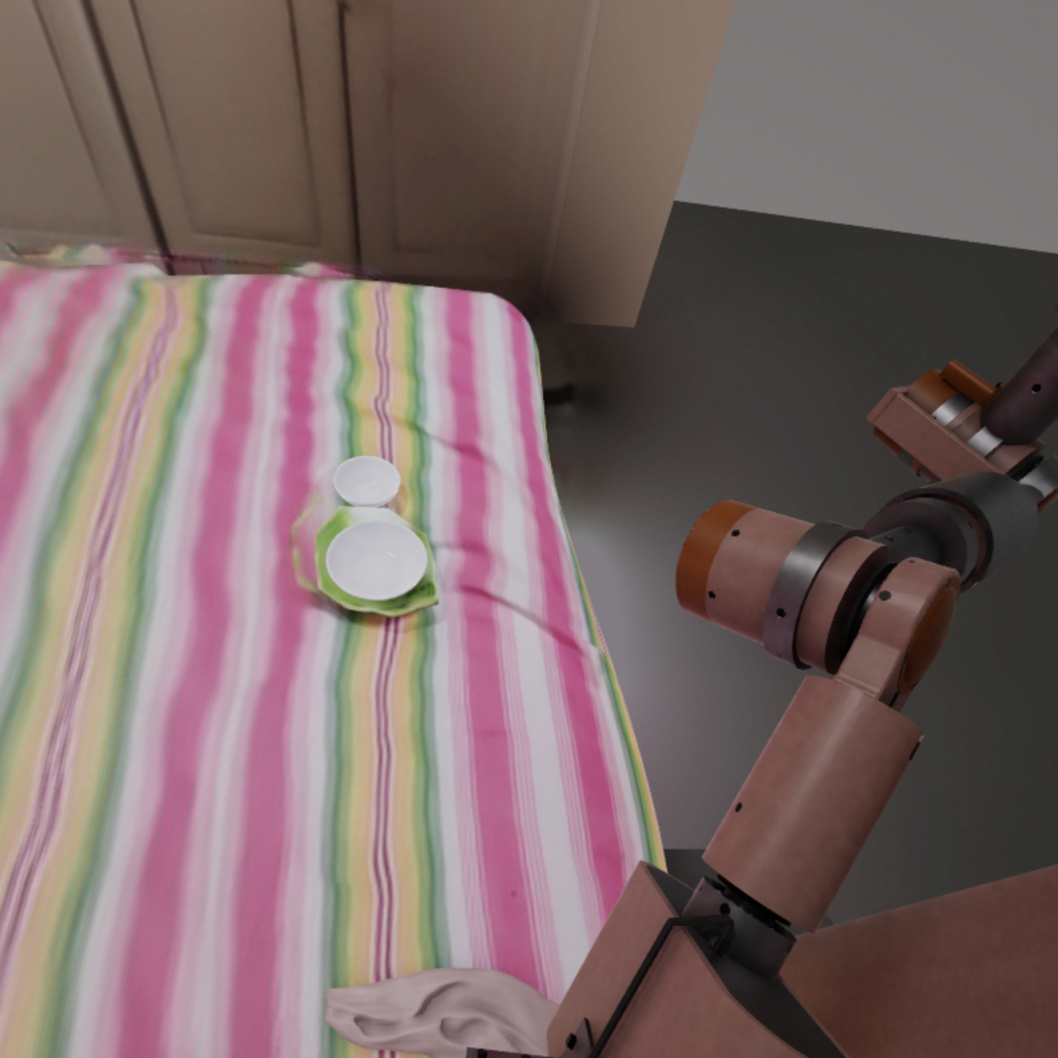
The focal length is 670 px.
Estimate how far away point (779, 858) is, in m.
0.222
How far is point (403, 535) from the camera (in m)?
0.557
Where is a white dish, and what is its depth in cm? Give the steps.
Location: (363, 561)
Opposite edges: (326, 560), (426, 560)
Apparent span = 426 - 326 = 100 px
Real span: about 7.7 cm
Depth = focal length * real span / apparent span = 670 * 7.7 / 100 = 51.6 cm
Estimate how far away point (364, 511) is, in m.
0.563
